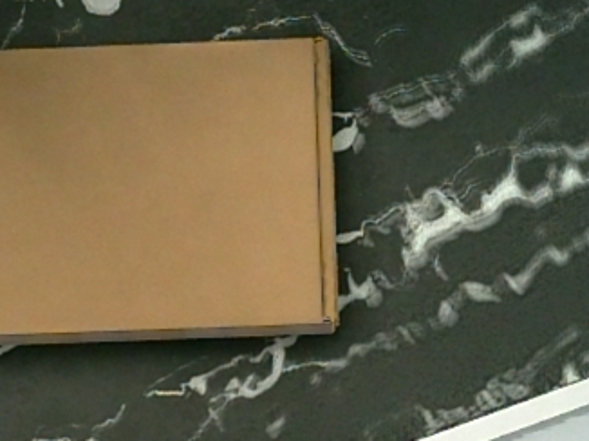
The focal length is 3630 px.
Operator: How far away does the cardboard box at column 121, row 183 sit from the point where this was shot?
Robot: 1.66 m
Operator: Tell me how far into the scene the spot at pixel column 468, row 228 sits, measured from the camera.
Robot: 1.69 m
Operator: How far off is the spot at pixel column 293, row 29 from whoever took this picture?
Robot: 1.70 m
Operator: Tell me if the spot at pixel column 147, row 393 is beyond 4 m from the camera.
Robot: nope
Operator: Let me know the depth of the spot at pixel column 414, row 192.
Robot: 1.69 m
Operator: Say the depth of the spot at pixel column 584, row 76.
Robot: 1.70 m
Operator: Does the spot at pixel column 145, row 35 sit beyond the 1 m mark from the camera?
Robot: yep
